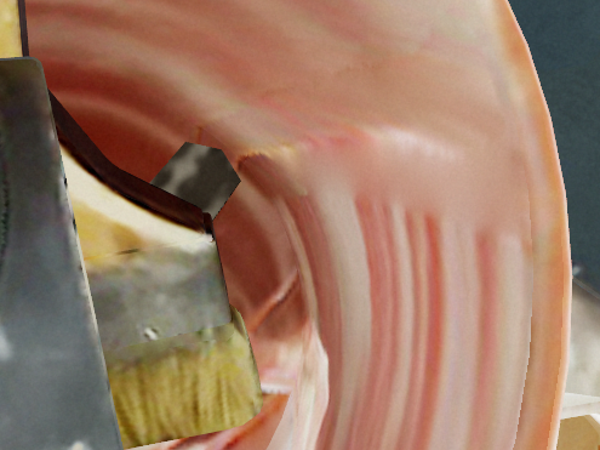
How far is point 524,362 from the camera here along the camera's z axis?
0.153 meters

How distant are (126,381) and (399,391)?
0.101 m

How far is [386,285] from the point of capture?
22.9 cm

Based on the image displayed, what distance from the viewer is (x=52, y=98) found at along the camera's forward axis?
246 millimetres

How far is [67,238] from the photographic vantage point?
0.810ft

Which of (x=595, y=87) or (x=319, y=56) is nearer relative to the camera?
(x=319, y=56)

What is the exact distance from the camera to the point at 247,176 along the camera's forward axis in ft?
1.065

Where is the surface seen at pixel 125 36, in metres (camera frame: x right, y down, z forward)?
(-0.056, -0.060, 0.299)

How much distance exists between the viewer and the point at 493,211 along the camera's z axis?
171mm

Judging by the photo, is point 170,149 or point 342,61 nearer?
point 342,61

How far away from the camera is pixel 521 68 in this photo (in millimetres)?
165

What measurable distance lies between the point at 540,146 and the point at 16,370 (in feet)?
0.548

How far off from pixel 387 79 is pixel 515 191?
0.188 ft

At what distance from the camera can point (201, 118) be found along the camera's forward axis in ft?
1.060

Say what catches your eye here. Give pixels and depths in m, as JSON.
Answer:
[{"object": "dark grey rectangular slab", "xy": [38, 397], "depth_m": 0.269}]

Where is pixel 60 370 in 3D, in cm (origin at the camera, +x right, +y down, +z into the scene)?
(-6.7, 4.0, 26.6)

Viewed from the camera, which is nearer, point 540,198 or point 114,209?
point 540,198
